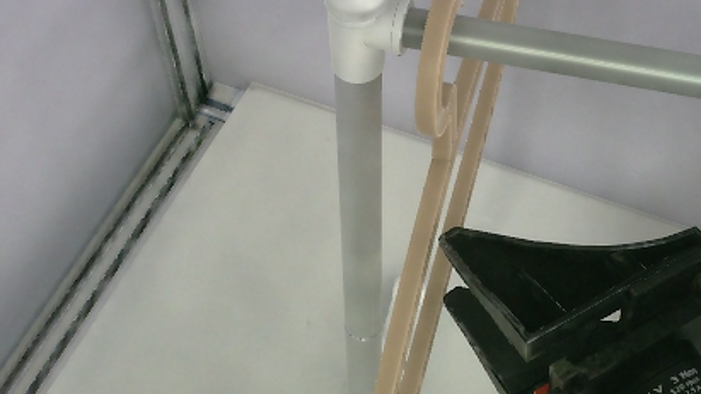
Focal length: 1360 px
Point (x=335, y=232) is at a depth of 122 cm.
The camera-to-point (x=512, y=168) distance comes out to 125 cm.
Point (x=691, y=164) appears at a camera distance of 113 cm.
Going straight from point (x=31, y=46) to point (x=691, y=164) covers 55 cm.
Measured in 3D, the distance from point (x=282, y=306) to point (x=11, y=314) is 24 cm.
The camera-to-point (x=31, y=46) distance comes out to 109 cm.
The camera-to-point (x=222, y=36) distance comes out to 129 cm.
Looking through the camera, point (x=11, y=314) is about 120 cm away.
